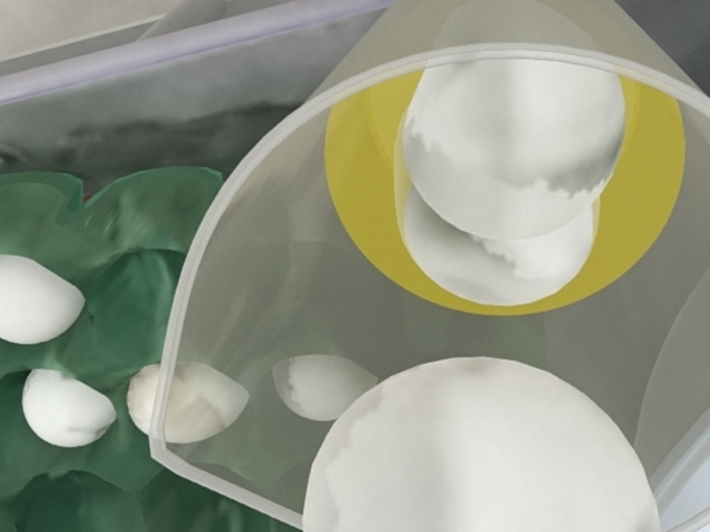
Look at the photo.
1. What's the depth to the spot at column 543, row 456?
4 in
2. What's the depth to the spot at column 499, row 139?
6 in
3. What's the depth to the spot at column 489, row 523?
4 in
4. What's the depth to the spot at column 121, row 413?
14 in
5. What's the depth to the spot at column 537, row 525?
4 in
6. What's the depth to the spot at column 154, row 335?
14 in
